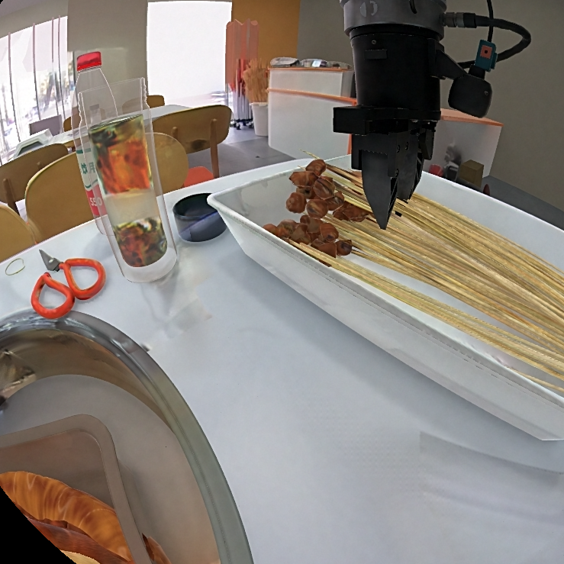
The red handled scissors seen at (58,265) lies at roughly twenty-seven centimetres from the camera.
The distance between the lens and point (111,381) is twenty-five centimetres.
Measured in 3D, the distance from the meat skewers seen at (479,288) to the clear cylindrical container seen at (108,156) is thirty-three centimetres.
